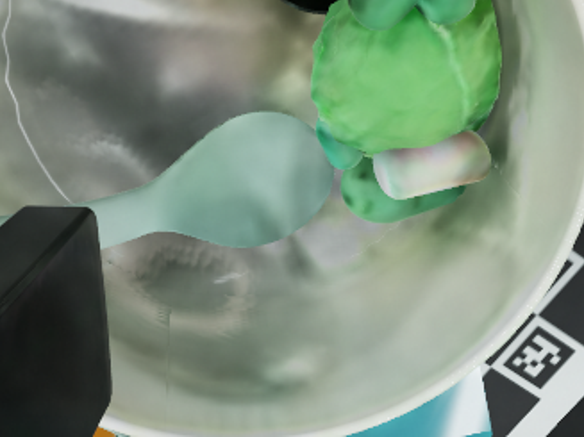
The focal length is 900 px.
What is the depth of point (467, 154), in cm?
19.3
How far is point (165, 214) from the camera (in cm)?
18.9
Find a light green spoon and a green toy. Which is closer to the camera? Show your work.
Light green spoon: at (236, 204), depth ≈ 21.1 cm
Green toy: at (422, 27), depth ≈ 17.6 cm
Compare the depths: 17.6 < 21.1
Closer to the camera: green toy
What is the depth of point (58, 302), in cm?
7.7
